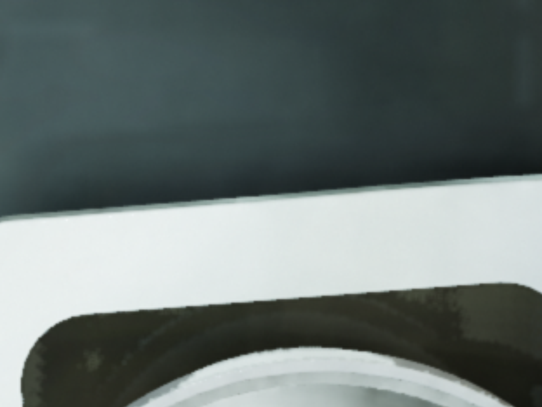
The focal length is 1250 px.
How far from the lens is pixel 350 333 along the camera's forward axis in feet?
0.825

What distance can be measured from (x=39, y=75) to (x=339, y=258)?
8.3 centimetres

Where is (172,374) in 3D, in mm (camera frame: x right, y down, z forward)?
(-20, 34, 251)

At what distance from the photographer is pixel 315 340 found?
25.1 cm

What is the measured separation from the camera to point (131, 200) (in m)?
0.284

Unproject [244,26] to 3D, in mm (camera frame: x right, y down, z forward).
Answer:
(-6, -39, 284)

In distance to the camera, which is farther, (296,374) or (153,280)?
(153,280)

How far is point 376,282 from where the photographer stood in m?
0.252

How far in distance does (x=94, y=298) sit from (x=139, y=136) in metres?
0.048

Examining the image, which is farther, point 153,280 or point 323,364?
point 153,280

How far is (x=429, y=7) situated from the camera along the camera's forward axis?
28.5 centimetres

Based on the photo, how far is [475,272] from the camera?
9.92 inches

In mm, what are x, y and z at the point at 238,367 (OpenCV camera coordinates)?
(-5, 26, 194)

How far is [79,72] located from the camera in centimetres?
28.3

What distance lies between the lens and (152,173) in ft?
0.932

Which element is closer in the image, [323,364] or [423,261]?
[323,364]

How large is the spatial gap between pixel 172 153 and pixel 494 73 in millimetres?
74

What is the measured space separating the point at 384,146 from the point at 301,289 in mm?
49

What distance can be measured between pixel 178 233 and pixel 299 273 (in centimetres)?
2.6

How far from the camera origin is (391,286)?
25.2 centimetres
